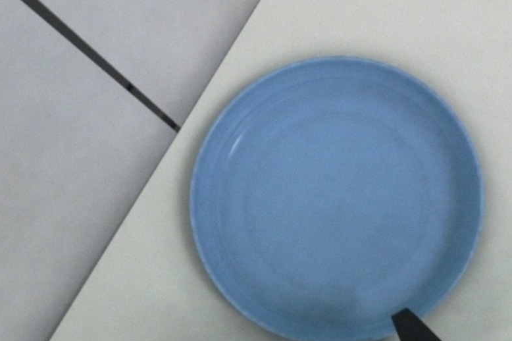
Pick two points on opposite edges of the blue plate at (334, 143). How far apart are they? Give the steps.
Actual span ≈ 19.9 cm
Edge pixels: (189, 201), (484, 201)
Apparent span = 484 − 189 = 295 px
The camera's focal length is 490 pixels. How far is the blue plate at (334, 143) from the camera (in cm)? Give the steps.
Distance = focal length × actual span / apparent span = 490 × 19.9 / 295 = 33.1 cm
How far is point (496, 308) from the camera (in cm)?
33.0
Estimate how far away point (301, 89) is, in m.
0.358
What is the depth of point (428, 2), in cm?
37.3
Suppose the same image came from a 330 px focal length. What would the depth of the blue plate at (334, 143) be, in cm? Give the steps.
Distance = focal length × actual span / apparent span = 330 × 19.9 / 295 = 22.3 cm
